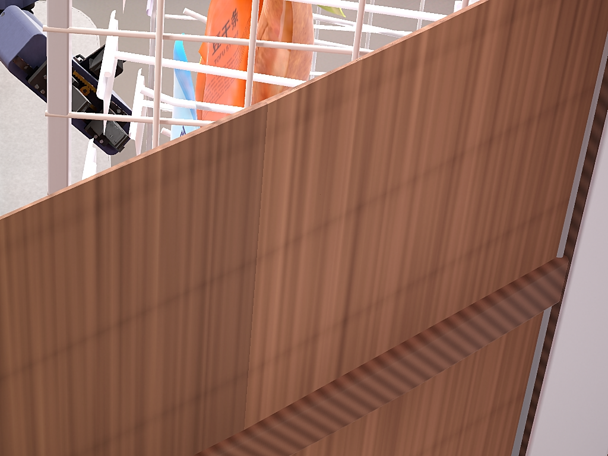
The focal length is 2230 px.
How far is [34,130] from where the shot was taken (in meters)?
3.042

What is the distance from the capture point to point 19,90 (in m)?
3.092

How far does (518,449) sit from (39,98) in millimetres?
1764

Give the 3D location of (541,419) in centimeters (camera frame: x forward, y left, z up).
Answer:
(139.1, -14.9, -12.0)

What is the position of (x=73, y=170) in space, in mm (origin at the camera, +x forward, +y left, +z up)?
(2997, 310, 77)

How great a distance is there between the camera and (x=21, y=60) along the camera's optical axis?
2.052 metres

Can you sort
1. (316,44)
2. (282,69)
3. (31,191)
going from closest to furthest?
(282,69) → (316,44) → (31,191)

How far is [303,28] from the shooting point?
1.830m

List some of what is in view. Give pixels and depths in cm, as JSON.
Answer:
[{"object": "white wire rack", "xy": [56, 143], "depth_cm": 125.0}]

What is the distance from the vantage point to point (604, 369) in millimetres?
1351

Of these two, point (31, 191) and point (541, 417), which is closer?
point (541, 417)

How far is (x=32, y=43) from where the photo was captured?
205.5 centimetres

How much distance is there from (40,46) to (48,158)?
0.816 metres

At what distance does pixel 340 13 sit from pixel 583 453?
65.8cm

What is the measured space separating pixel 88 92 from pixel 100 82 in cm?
60.4

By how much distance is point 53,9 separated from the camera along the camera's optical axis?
1177 millimetres

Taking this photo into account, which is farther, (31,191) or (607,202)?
(31,191)

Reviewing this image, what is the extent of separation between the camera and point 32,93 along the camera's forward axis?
3.090 meters
